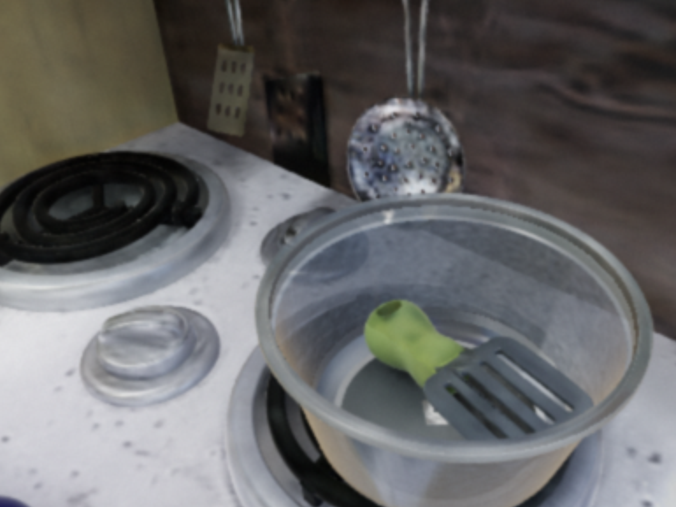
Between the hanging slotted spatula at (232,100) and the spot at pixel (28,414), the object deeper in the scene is the hanging slotted spatula at (232,100).
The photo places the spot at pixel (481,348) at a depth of 17.5 cm.
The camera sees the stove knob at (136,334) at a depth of 24.5 cm.
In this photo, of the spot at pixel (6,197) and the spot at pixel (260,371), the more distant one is the spot at pixel (6,197).
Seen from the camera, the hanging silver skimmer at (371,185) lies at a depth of 23.9 cm.
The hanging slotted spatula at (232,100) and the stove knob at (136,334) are 11.0 cm apart.
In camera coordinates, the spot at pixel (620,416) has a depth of 22.1 cm.
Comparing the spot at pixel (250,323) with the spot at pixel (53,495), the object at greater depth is the spot at pixel (250,323).
